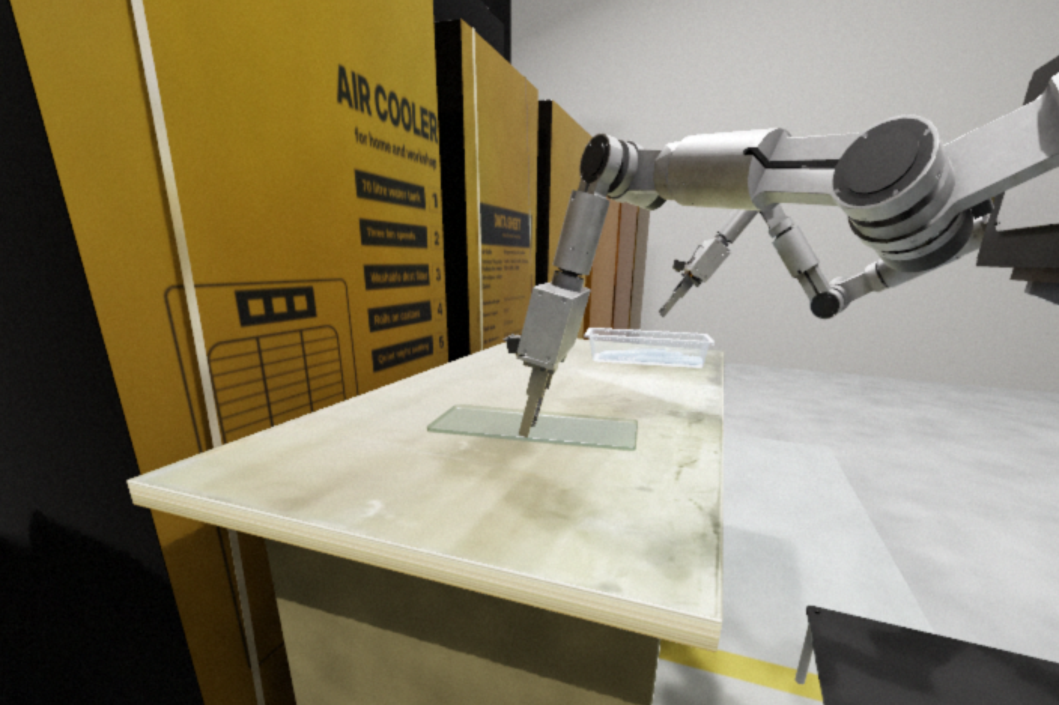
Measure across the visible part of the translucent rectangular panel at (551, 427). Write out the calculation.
True size ≈ 29.1 cm
Edge pixels: (436, 418), (637, 435)
Size in pixels = √((637 - 436)² + (435 - 418)²) = 202 px
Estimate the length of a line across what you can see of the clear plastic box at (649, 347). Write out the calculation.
True size ≈ 26.5 cm
Edge pixels: (589, 344), (706, 351)
Size in pixels = √((706 - 589)² + (351 - 344)²) = 117 px
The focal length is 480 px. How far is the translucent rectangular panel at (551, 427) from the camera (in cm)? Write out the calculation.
Distance from the camera = focal length × true size / size in pixels = 480 × 29.1 / 202 = 69.1 cm
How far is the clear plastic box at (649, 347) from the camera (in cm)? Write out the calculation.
Distance from the camera = focal length × true size / size in pixels = 480 × 26.5 / 117 = 108.7 cm
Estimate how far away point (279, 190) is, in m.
0.689
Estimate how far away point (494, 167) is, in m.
1.364
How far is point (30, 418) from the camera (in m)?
0.601
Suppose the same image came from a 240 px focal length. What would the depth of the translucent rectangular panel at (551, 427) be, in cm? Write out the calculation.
Distance from the camera = focal length × true size / size in pixels = 240 × 29.1 / 202 = 34.6 cm
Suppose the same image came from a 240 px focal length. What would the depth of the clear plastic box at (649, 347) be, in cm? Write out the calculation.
Distance from the camera = focal length × true size / size in pixels = 240 × 26.5 / 117 = 54.4 cm
